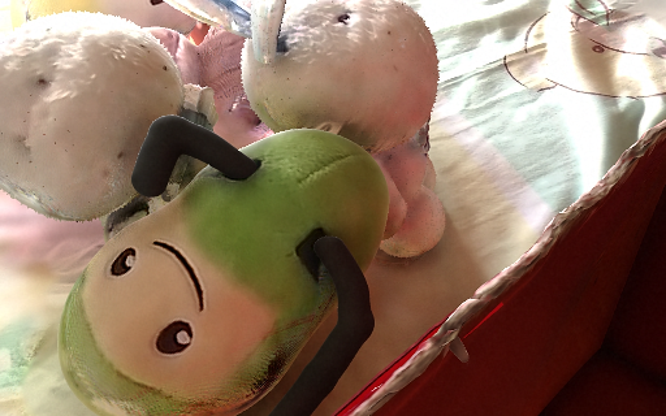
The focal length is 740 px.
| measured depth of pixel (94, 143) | 23.5 cm |
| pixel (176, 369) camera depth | 22.4 cm |
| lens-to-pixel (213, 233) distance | 22.6 cm |
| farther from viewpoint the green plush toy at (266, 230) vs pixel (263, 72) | pixel (263, 72) |
